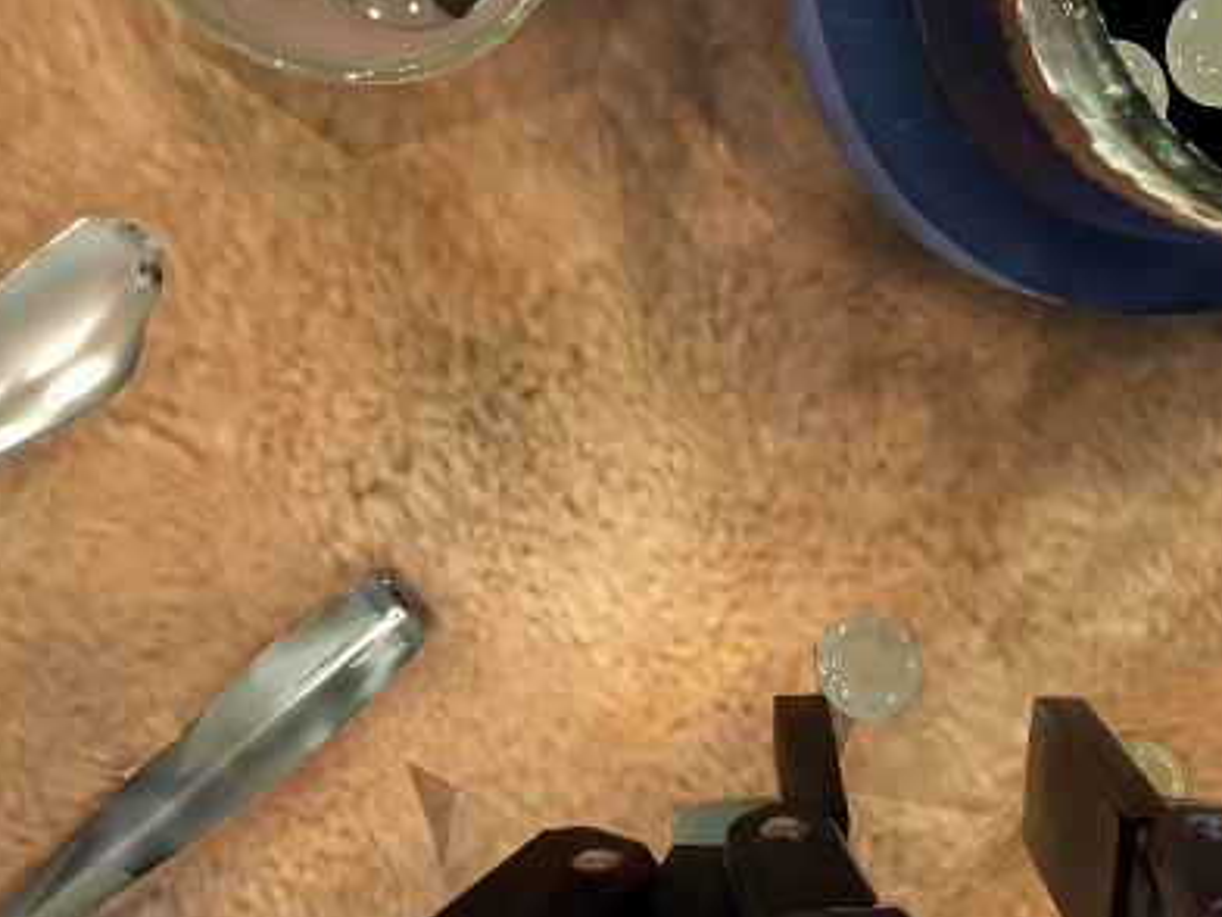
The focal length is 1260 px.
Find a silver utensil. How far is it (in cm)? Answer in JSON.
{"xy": [207, 768], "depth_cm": 21.8}
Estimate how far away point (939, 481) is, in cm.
21.7
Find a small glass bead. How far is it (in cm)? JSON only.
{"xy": [861, 678], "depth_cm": 21.8}
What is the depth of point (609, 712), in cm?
22.1
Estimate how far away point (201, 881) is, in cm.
22.7
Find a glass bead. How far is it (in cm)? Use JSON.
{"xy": [1207, 42], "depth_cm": 18.5}
